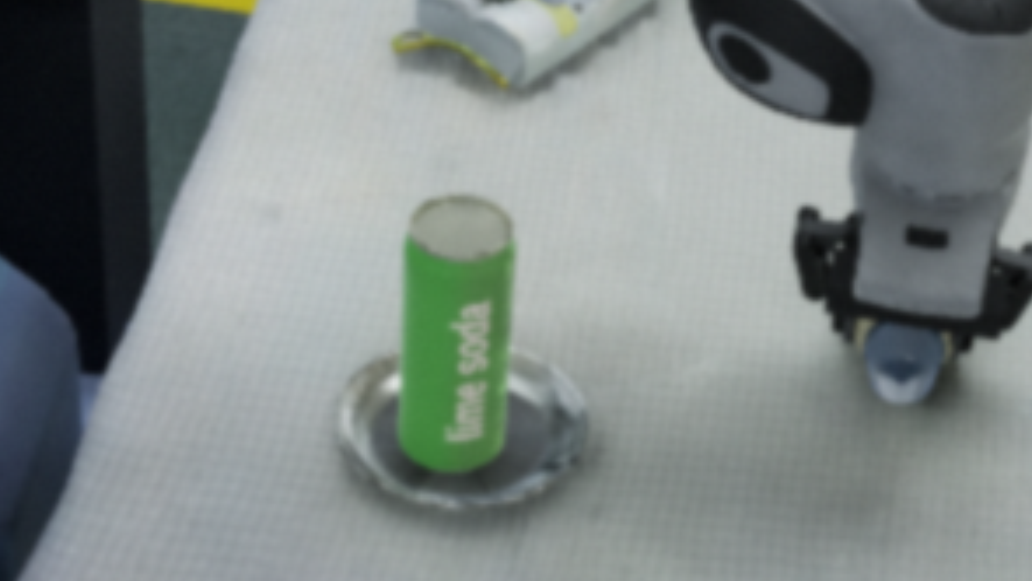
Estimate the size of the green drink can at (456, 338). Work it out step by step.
Real size ≈ 14.9 cm
Edges: (452, 472), (461, 196)
Size in pixels = √((461 − 452)² + (472 − 196)²) = 276 px
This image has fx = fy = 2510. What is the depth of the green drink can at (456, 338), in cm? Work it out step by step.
Distance = focal length × real size / size in pixels = 2510 × 14.9 / 276 = 135.5 cm
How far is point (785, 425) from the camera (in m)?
1.392
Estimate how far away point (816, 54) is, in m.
1.184
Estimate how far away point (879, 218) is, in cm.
124.7
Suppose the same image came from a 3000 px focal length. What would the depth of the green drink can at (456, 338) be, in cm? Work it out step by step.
Distance = focal length × real size / size in pixels = 3000 × 14.9 / 276 = 162.0 cm
